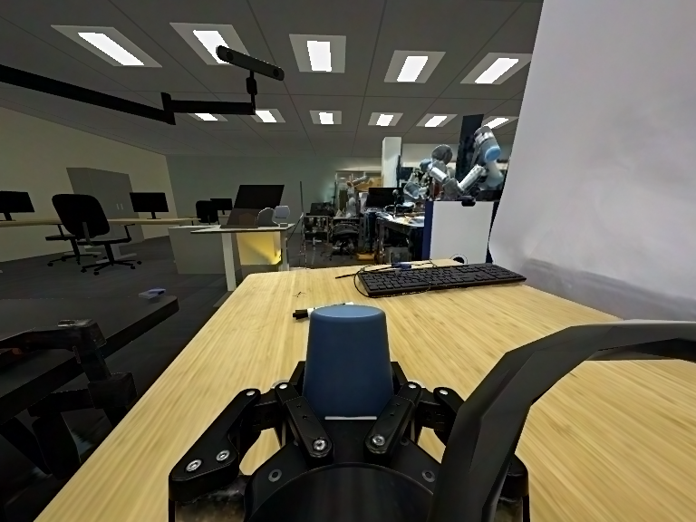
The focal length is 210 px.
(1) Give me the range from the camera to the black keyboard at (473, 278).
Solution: around 556mm
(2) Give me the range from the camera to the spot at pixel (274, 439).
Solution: around 194mm
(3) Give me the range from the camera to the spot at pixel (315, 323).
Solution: around 148mm
